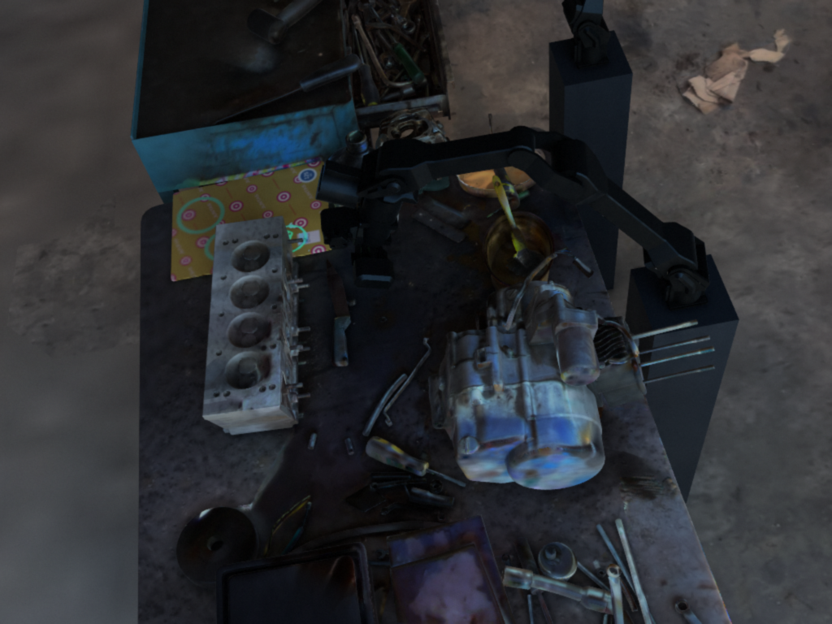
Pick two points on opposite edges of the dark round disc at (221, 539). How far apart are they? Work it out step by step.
True span ≈ 12.0 cm
Edge pixels: (180, 569), (250, 520)
Apparent span = √((250 − 180)² + (569 − 520)²) = 85 px
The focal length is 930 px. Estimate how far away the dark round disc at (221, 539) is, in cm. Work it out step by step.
Distance from the camera = focal length × true span / apparent span = 930 × 12.0 / 85 = 131.3 cm
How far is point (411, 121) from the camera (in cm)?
173.1
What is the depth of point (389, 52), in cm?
191.4
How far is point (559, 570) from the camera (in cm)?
126.8
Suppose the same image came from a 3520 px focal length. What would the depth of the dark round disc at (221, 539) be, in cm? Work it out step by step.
Distance from the camera = focal length × true span / apparent span = 3520 × 12.0 / 85 = 496.9 cm
